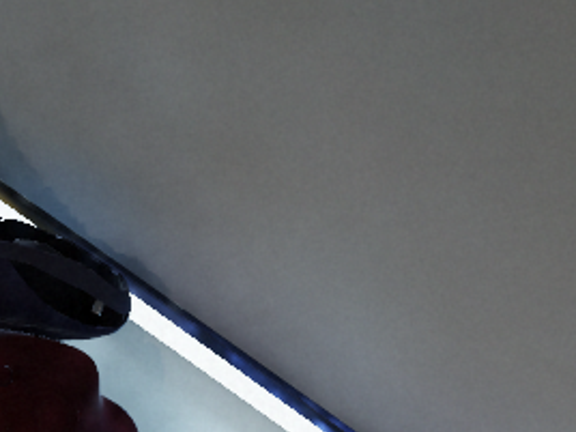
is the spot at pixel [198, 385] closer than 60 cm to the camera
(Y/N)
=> N
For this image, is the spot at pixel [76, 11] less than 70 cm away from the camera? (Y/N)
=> N
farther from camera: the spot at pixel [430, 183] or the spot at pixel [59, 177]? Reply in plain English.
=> The spot at pixel [59, 177] is the more distant one.
